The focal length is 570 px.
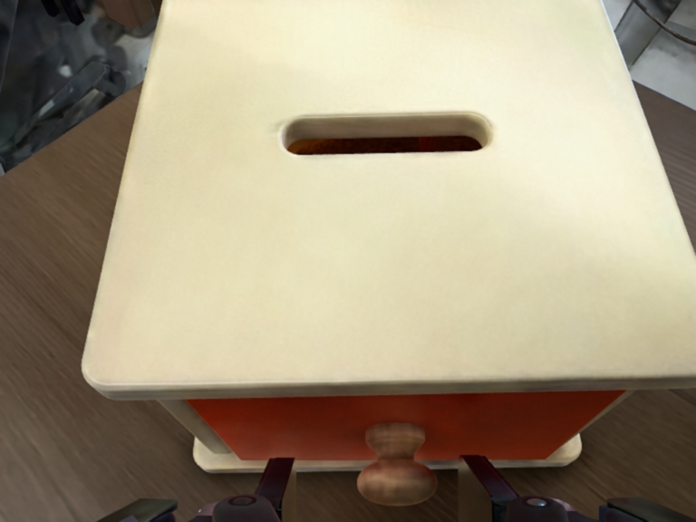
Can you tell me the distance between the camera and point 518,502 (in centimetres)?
11.8

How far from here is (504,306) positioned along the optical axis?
0.136 meters

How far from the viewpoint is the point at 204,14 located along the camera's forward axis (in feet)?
0.627

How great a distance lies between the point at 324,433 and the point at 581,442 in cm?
11.2

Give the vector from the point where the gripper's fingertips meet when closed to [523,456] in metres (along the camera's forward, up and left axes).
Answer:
(0.043, -0.004, -0.055)

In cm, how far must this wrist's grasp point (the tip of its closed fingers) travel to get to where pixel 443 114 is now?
11.1

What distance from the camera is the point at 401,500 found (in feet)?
0.525

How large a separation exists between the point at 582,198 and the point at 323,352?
8.0cm

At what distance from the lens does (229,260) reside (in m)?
0.144

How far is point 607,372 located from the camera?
0.128 metres

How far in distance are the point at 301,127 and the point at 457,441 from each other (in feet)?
0.370

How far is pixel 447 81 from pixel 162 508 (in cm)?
13.7

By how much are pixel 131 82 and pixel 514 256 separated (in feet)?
4.547

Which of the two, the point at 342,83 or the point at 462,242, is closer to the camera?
the point at 462,242

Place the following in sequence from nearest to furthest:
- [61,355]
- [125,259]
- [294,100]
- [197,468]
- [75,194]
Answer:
[125,259]
[294,100]
[197,468]
[61,355]
[75,194]

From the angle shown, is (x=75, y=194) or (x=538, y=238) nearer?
(x=538, y=238)

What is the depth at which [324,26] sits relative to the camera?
18.7 centimetres

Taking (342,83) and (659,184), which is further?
(342,83)

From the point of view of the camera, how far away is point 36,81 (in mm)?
1351

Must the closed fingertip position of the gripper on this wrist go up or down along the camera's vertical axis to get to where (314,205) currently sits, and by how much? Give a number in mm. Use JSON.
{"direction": "up", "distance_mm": 81}

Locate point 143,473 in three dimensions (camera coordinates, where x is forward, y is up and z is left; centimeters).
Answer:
(22.3, -8.3, 8.0)

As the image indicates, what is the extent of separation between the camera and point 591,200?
15.1cm

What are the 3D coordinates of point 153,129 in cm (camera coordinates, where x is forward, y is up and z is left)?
(16.6, 3.8, 5.6)

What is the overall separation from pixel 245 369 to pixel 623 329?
0.289ft

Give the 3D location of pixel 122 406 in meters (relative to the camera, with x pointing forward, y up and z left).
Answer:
(0.237, -0.060, 0.094)

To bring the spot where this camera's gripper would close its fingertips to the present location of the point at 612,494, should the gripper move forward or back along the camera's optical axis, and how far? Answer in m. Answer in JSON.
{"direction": "forward", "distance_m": 0.053}

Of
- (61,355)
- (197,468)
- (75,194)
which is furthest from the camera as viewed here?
(75,194)
